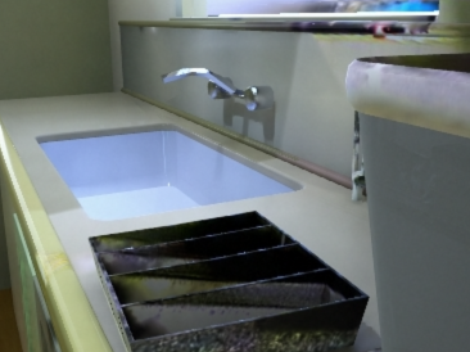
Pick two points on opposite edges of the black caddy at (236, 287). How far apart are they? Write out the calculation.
Actual size: about 21.8 cm
Edge pixels: (112, 314), (332, 268)
Size in pixels = sqrt((332 - 112)^2 + (314 - 268)^2) = 225 px
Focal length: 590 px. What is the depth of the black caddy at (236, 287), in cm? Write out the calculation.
Depth = focal length * actual size / size in pixels = 590 * 21.8 / 225 = 57.2 cm
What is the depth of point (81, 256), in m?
0.761
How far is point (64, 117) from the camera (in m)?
1.819
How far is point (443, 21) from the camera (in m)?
0.803
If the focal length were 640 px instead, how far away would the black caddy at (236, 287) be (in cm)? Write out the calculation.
Depth = focal length * actual size / size in pixels = 640 * 21.8 / 225 = 62.0 cm
